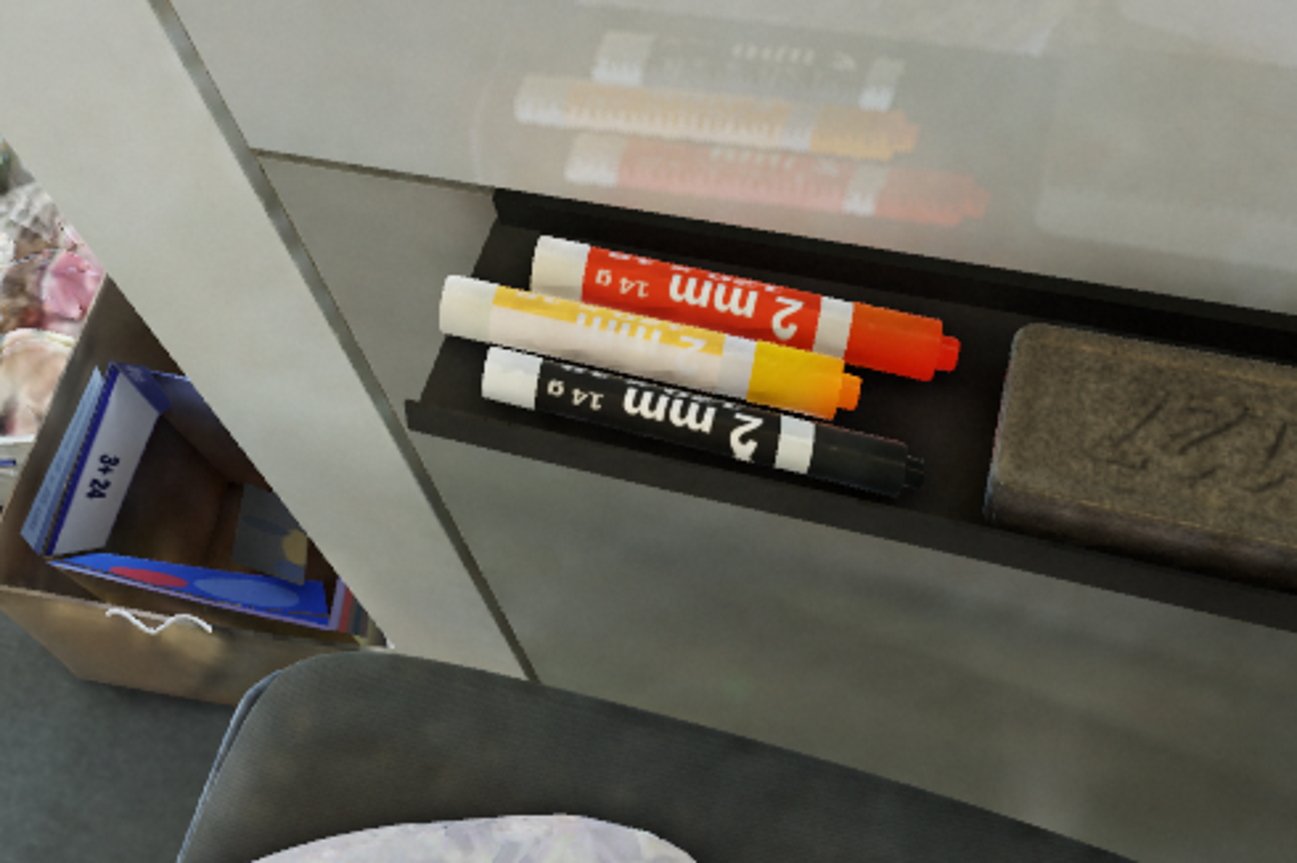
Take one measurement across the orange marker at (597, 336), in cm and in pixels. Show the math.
Actual size ≈ 9.3 cm
Endpoints: (442, 302), (751, 370)
Size in the image = √((751 - 442)² + (370 - 302)²) = 316 px
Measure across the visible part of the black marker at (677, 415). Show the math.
Actual size ≈ 12.2 cm
Endpoints: (485, 369), (923, 475)
Size in the image = √((923 - 485)² + (475 - 369)²) = 451 px
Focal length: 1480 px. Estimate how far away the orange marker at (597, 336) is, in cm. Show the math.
Depth = focal length × actual size / size in the image = 1480 × 9.3 / 316 = 43.6 cm
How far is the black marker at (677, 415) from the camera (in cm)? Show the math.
Depth = focal length × actual size / size in the image = 1480 × 12.2 / 451 = 40.0 cm
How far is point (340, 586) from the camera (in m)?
1.10
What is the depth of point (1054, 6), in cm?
32.1
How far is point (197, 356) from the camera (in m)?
0.68
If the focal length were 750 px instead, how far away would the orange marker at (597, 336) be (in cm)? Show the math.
Depth = focal length × actual size / size in the image = 750 × 9.3 / 316 = 22.1 cm
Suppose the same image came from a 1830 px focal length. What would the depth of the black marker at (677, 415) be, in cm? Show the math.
Depth = focal length × actual size / size in the image = 1830 × 12.2 / 451 = 49.5 cm
